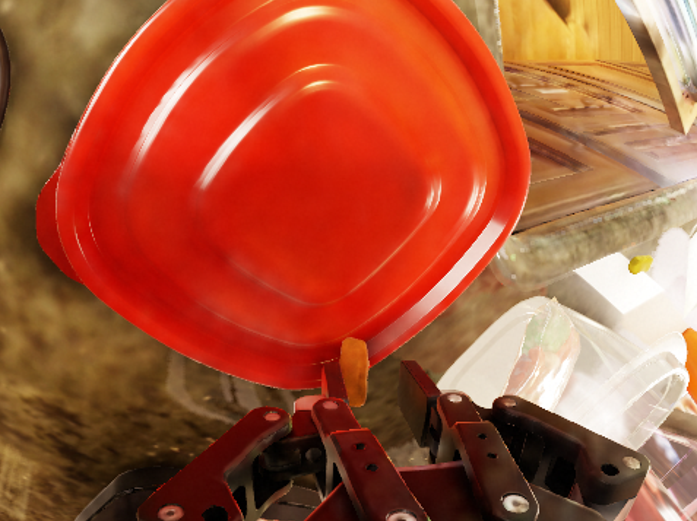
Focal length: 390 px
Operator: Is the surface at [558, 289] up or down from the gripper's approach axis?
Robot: up
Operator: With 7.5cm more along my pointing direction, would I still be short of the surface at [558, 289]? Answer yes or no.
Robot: No
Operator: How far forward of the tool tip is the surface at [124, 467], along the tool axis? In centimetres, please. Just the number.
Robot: 2.2
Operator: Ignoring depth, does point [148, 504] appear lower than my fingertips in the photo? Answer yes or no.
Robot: Yes
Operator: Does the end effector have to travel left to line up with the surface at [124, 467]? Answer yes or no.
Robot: Yes
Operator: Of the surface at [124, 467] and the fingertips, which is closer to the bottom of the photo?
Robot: The surface at [124, 467]
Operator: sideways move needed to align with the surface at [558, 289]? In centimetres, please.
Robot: right by 12.5
